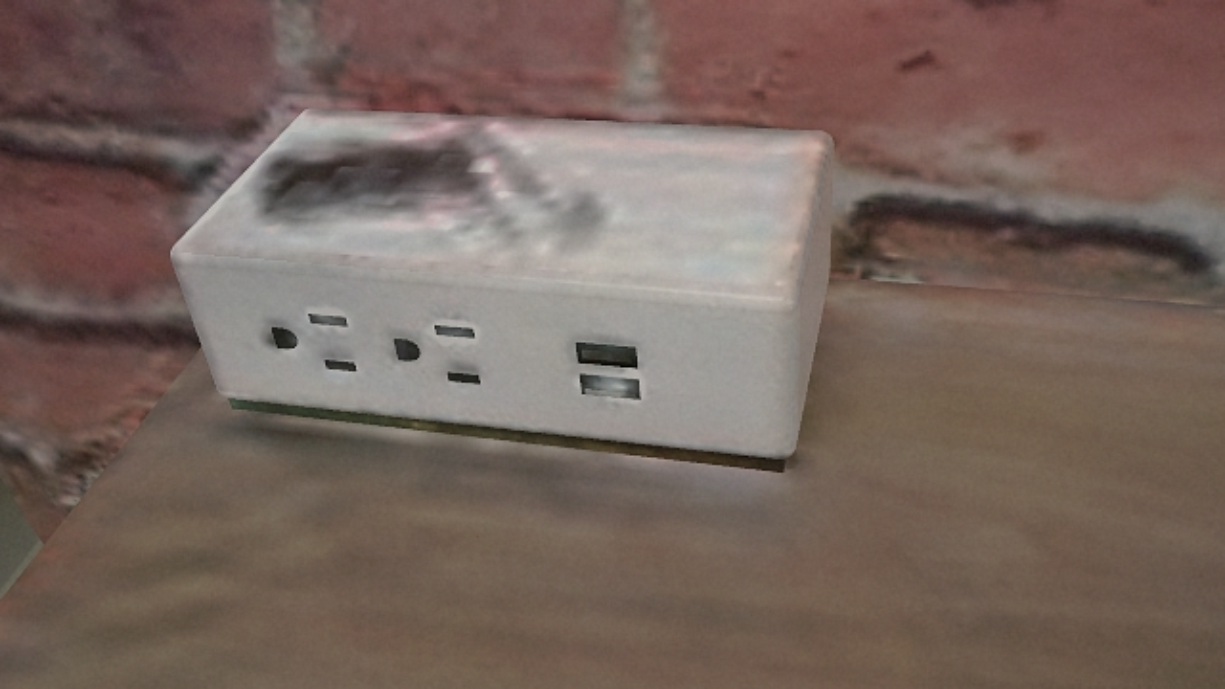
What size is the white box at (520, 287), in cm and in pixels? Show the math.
True span ~ 14.2 cm
Edges: (176, 271), (824, 302)
Span in pixels = sqrt((824 - 176)**2 + (302 - 271)**2) = 649 px
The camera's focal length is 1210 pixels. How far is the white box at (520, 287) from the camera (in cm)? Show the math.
Distance from the camera = focal length * true span / span in pixels = 1210 * 14.2 / 649 = 26.5 cm
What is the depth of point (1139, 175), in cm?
30.1
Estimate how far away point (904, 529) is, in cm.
25.0
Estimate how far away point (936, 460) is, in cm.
26.4
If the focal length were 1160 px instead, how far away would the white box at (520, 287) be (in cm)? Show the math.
Distance from the camera = focal length * true span / span in pixels = 1160 * 14.2 / 649 = 25.4 cm
